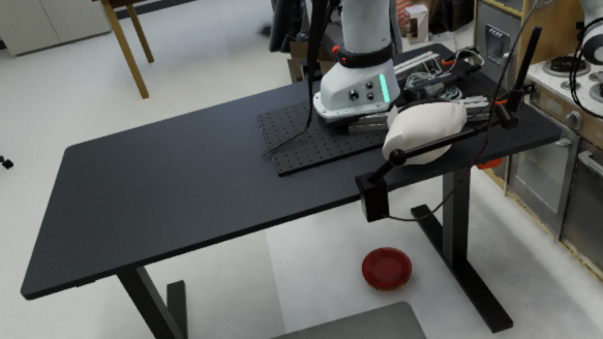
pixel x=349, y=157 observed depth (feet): 3.7
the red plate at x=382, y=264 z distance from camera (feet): 5.7
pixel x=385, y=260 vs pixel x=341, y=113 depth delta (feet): 1.9
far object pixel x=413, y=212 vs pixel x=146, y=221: pixel x=413, y=212
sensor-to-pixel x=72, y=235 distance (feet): 3.5
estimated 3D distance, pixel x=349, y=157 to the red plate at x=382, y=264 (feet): 2.4
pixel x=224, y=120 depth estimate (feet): 4.5
